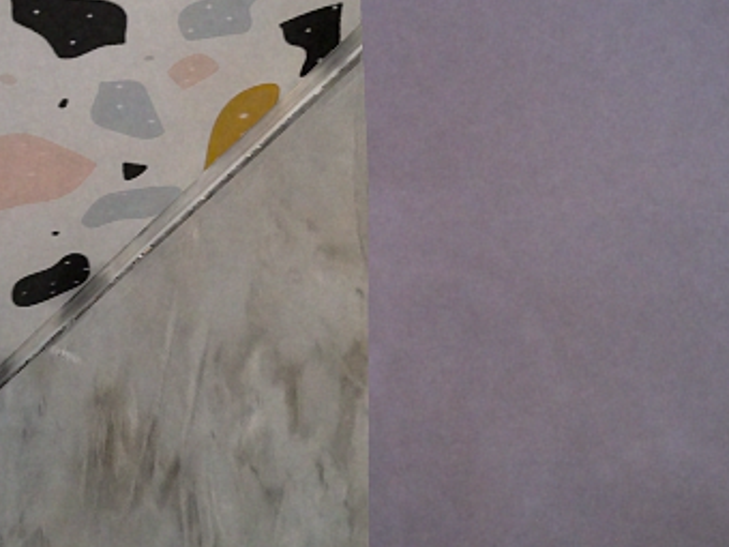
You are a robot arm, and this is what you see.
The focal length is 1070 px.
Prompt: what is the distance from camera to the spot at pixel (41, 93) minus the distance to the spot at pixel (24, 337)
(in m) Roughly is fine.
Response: -0.15 meters

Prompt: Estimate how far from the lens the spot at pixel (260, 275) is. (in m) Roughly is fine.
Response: 0.41 meters

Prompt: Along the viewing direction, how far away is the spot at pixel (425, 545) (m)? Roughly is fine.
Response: 0.11 meters

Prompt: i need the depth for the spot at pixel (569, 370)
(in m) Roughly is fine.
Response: 0.12 meters

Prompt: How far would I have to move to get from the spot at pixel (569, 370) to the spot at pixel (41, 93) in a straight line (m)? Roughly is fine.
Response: 0.35 meters

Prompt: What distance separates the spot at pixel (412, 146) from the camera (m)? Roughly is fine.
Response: 0.12 meters

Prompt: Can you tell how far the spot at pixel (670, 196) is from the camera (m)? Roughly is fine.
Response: 0.13 meters

